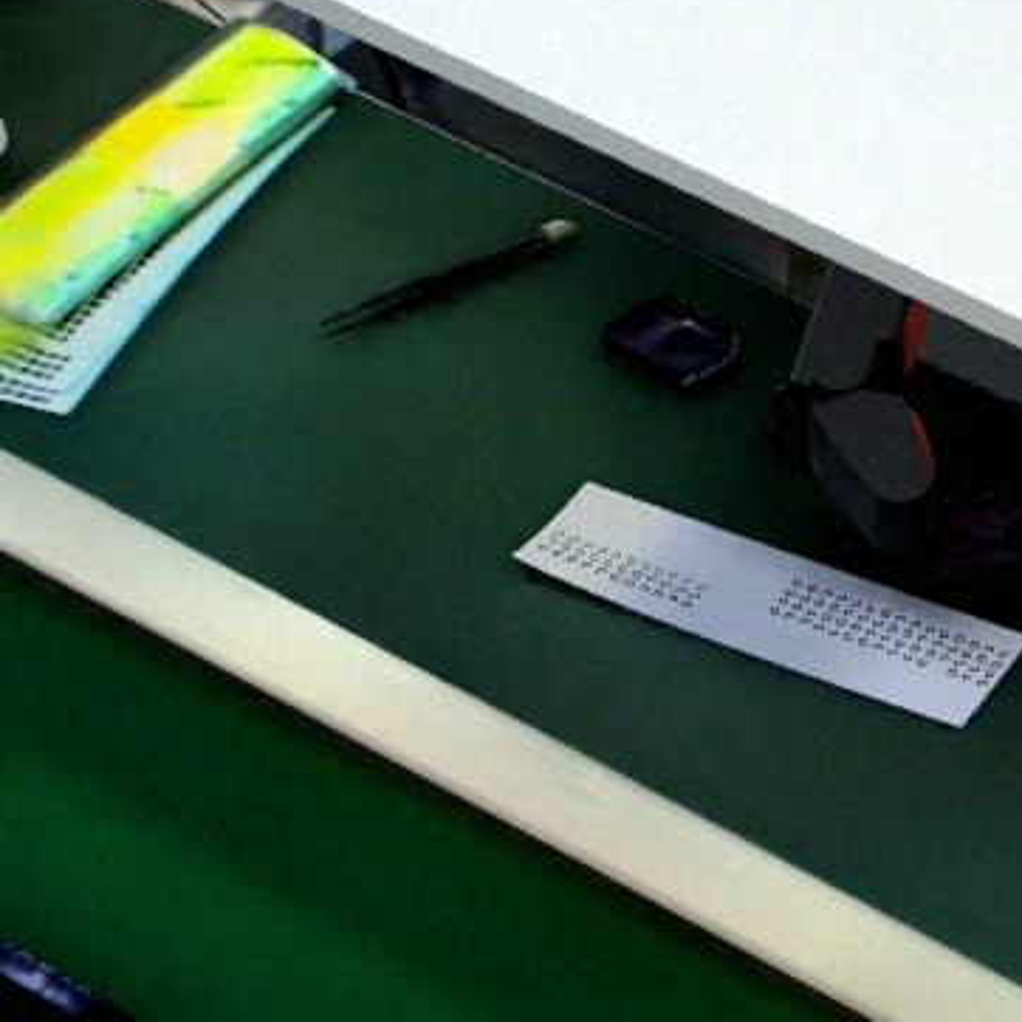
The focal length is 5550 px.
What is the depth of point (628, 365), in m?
2.253
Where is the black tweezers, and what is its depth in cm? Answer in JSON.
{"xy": [450, 272], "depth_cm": 228.2}
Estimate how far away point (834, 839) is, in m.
2.038
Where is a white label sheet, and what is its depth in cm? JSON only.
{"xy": [729, 608], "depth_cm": 213.4}
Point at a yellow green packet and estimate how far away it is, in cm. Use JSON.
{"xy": [179, 117], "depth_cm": 235.3}
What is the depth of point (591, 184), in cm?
325.3
